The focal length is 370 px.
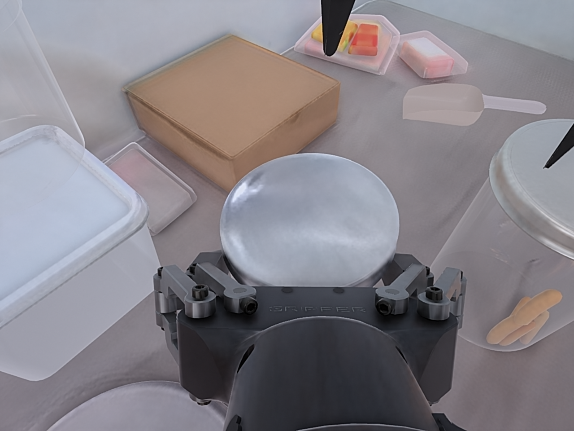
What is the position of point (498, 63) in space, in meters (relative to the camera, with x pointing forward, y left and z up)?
(0.504, -0.292, 0.210)

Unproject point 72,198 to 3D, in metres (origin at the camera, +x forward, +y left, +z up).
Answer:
(0.230, 0.135, 0.011)

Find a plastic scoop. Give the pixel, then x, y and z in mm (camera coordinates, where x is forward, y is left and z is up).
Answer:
[473, 102], at (428, -218, 132)

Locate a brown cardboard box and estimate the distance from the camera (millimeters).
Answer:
[215, 131], 327 millimeters

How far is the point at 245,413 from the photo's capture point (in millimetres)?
70

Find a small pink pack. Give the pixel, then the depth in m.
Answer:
[436, 65], 0.457 m

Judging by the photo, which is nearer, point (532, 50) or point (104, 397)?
point (104, 397)

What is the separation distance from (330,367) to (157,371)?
22.2 centimetres

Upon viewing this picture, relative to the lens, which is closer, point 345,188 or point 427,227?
point 345,188

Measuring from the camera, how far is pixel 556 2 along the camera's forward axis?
0.492m

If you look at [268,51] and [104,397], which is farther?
[268,51]

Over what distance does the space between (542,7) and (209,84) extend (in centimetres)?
47.9

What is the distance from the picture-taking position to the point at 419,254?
0.314 metres

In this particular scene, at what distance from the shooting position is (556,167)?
0.184 meters

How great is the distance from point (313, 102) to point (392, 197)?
0.647 ft

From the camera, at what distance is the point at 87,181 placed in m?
0.240

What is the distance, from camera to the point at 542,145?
19.3 cm

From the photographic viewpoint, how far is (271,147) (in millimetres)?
345

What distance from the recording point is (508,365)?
25.8cm

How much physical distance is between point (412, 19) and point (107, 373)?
62.8 centimetres
